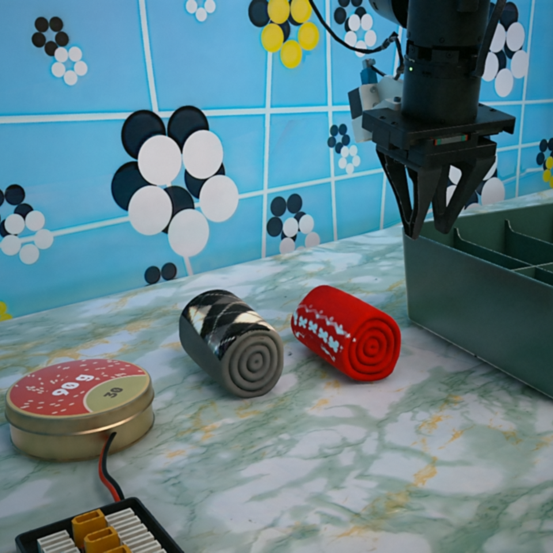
Tell me the width of the red rolled sock at (353, 352) in the real world. Answer: ~54 mm
